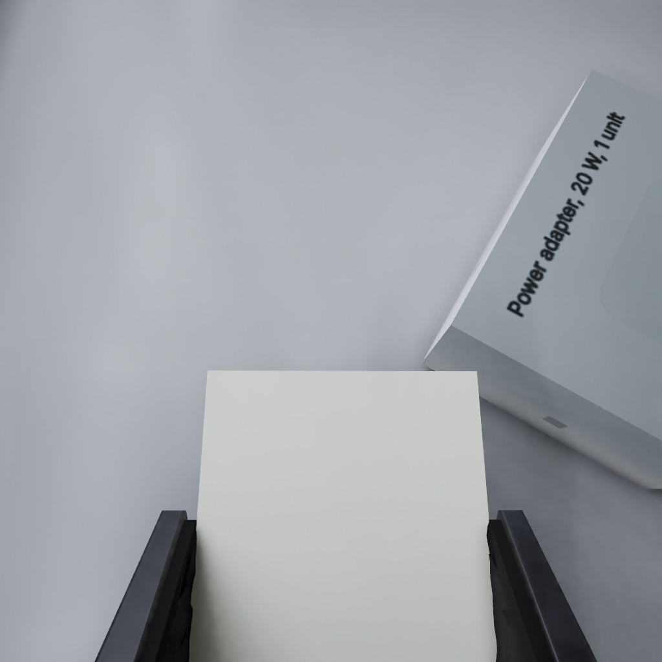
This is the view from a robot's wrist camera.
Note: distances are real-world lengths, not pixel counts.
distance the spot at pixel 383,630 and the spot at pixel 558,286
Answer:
The distance is about 10.1 centimeters.
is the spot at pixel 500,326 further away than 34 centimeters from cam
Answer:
no
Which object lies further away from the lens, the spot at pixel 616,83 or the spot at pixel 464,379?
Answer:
the spot at pixel 616,83
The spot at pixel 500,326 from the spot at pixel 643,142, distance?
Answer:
I'd say 7.5 centimeters.
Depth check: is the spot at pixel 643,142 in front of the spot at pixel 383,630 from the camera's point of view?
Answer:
no
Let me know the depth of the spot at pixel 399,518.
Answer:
Close to 8.8 centimeters.
